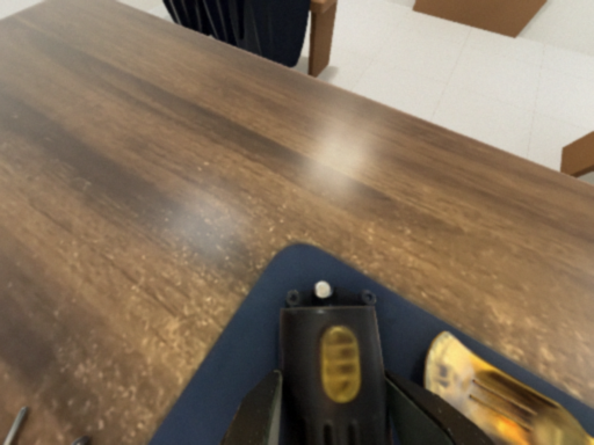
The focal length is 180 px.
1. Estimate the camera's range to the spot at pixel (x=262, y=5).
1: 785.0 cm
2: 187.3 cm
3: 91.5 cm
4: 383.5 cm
3
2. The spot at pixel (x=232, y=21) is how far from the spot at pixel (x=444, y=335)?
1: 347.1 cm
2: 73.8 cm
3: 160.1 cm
3
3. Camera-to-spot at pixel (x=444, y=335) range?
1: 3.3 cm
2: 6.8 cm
2
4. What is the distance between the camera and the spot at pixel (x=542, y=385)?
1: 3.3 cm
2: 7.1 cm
2
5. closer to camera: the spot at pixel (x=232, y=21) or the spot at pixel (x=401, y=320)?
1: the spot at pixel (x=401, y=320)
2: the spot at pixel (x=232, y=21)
1
